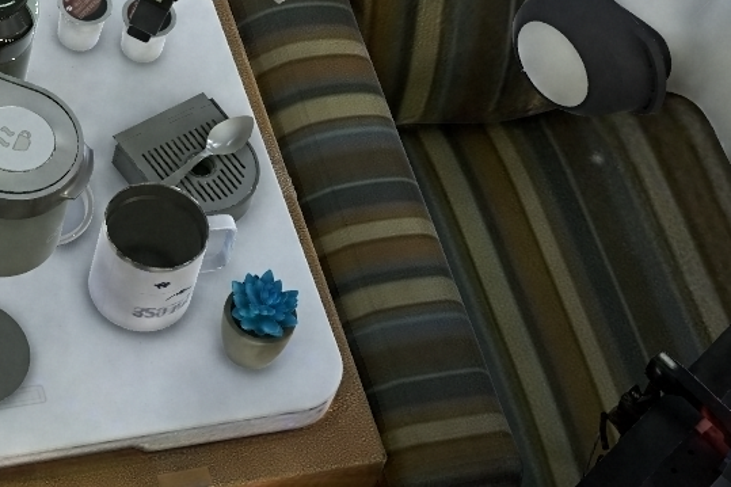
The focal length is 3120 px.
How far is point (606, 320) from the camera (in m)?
2.997
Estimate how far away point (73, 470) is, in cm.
259.2
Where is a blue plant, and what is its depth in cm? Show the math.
Location: (254, 308)
Endpoints: (221, 319), (296, 319)
Size in the image = 296 - 221 = 75 px
Physical size ≈ 6.3 cm
Depth = focal length · physical size / size in the image = 3120 · 6.3 / 75 = 262.1 cm
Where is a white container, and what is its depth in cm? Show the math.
Location: (147, 284)
Endpoints: (121, 326), (187, 194)
Size in the image = √((187 - 121)² + (326 - 194)²) = 148 px
Physical size ≈ 12.5 cm
Depth = focal length · physical size / size in the image = 3120 · 12.5 / 148 = 263.5 cm
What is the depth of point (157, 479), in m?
2.596
